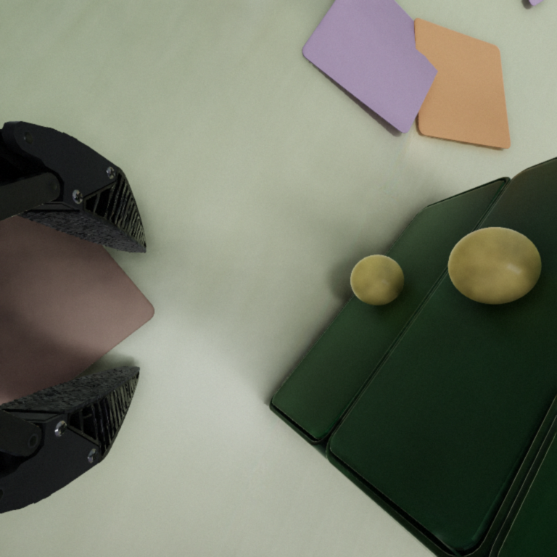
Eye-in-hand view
1. I want to know how far the orange card seen at 463,95 is from the camera.
A. 29.4 cm
B. 2.9 cm
C. 13.6 cm
D. 6.3 cm
A
2. Is the spot at 3,317 nearer the camera than the purple card seen at 385,52 is?
A. Yes
B. No
A
3. Can you tell how far the spot at 349,422 is from the camera?
A. 23.1 cm
B. 14.3 cm
C. 60.3 cm
D. 37.3 cm
B
